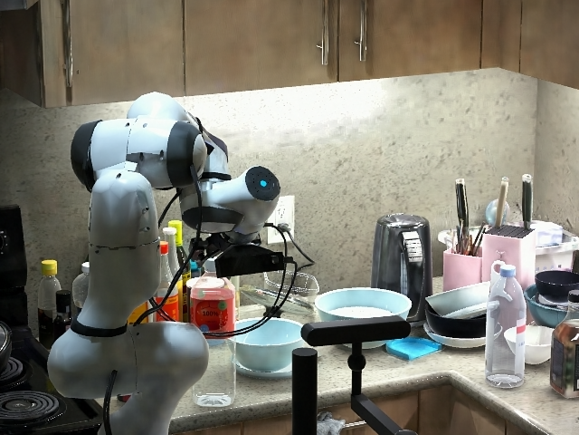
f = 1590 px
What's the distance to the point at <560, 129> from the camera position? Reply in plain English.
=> Maybe 13.2 ft.
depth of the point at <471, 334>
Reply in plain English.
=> I'd say 11.7 ft.
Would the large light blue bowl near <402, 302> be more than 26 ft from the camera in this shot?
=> no
